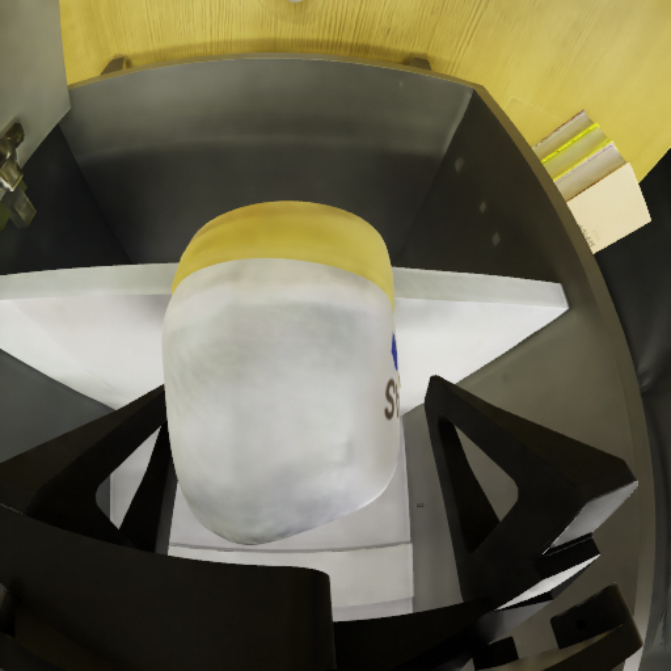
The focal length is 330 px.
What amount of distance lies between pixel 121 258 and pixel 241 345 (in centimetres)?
41.9

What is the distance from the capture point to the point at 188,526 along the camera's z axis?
317mm

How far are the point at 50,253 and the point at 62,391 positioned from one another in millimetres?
132

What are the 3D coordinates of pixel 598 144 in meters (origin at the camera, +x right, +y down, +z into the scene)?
(0.339, -0.246, 0.284)

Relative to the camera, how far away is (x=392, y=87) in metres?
0.211

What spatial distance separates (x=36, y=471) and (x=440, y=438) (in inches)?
4.45

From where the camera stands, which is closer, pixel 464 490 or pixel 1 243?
pixel 464 490

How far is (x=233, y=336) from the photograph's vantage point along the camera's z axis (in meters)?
0.061

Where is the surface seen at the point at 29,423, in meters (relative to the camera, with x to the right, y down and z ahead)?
(-0.260, 0.075, 0.191)

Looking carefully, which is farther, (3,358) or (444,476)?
(3,358)

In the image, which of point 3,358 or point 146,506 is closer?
point 146,506

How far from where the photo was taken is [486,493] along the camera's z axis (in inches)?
8.17

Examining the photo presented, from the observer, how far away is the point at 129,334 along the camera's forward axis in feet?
0.494

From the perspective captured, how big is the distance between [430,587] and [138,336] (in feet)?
1.158

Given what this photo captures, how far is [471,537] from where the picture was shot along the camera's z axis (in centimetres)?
8.3

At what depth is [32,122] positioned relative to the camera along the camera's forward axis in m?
0.133

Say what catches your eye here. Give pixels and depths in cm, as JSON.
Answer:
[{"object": "white canvas shoe", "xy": [281, 455], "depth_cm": 5.5}, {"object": "book", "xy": [568, 134], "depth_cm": 32.7}]

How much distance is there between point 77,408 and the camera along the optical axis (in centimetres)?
27.1
